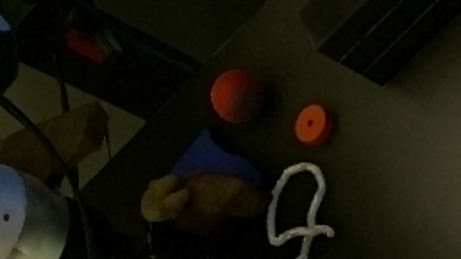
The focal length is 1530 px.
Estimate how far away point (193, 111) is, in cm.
148.9
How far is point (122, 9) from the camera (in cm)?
246.1
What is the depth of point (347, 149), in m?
1.33
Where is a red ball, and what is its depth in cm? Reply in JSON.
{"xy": [227, 100], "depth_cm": 139.8}
